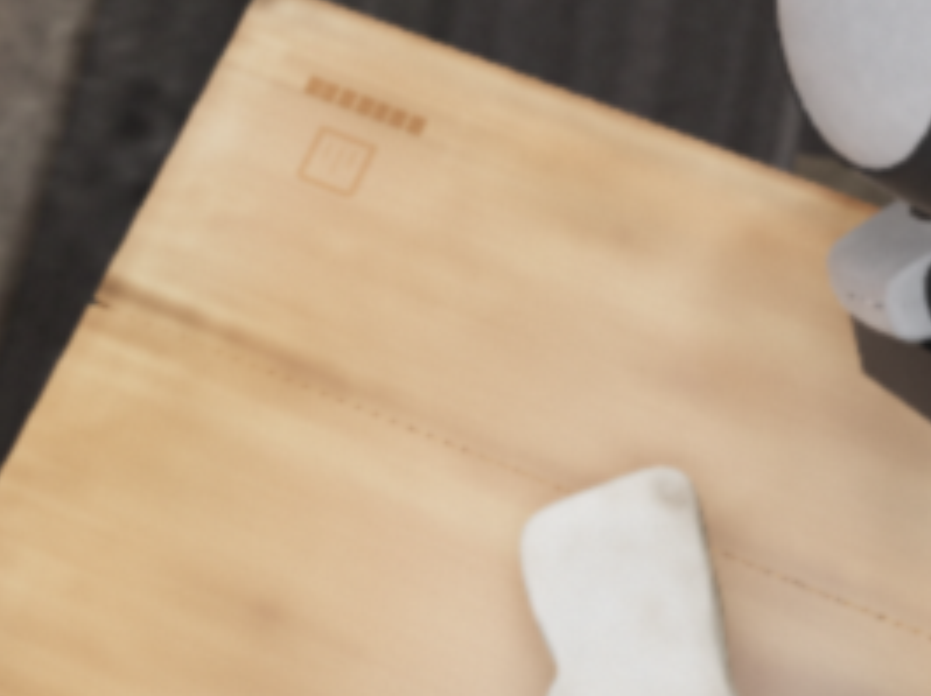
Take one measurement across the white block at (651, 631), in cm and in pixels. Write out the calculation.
Physical size: about 6.2 cm
Edges: (549, 653), (723, 616)
Size in the image = sqrt((723 - 549)^2 + (653 - 616)^2) = 178 px
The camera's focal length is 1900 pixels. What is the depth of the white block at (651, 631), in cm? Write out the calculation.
Distance from the camera = focal length * physical size / size in the image = 1900 * 6.2 / 178 = 66.2 cm
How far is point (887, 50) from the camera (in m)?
0.405
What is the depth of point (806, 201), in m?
0.733
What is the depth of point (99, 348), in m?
0.721
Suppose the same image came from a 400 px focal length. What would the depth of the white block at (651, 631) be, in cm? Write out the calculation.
Distance from the camera = focal length * physical size / size in the image = 400 * 6.2 / 178 = 13.9 cm
